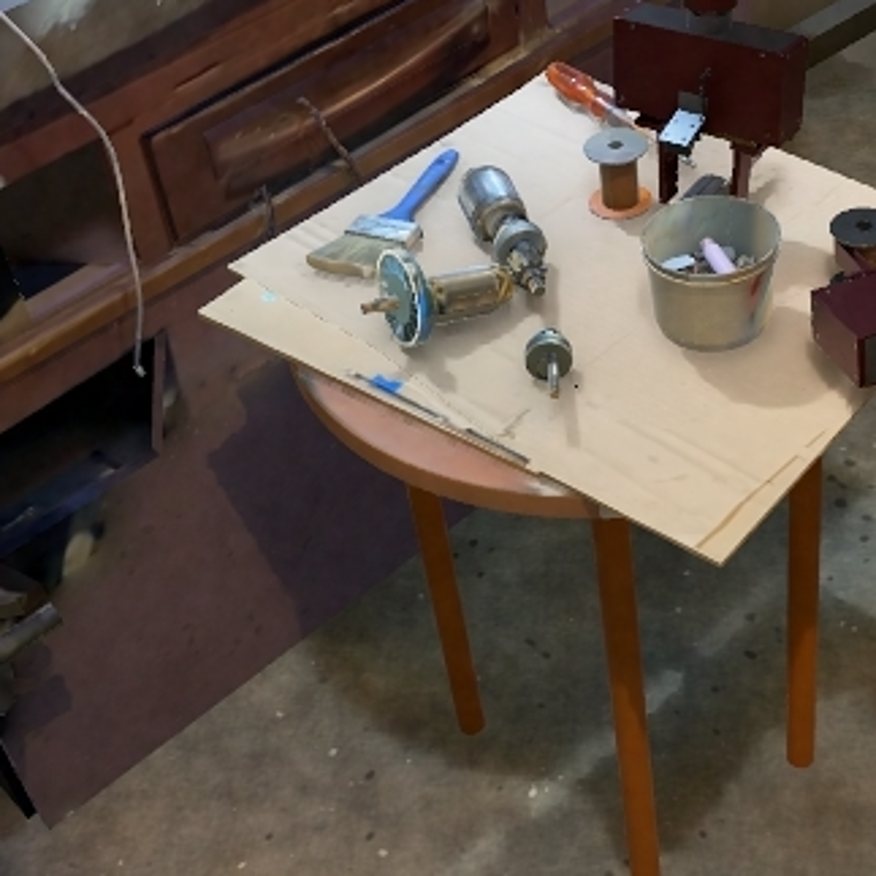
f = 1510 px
Query: Ranking the long armature at [494, 199] and the brown wooden furniture at [359, 85] by distance from the camera, which comes out farther?
Result: The brown wooden furniture
Query: How wide do my fingers need to spread to hold the grey parts tub at [730, 318] (cm)? Round it. Spell it out.
Result: Ten centimetres
Query: Distance from the blue handled paint brush at [343, 256] to the long armature at [494, 199] (cm)? Round it. Spell it out.
Result: Fifteen centimetres
Query: What distance is the grey parts tub at [730, 318] from the camera at (cm)? Round it. Spell it out.
Result: One hundred twenty-one centimetres
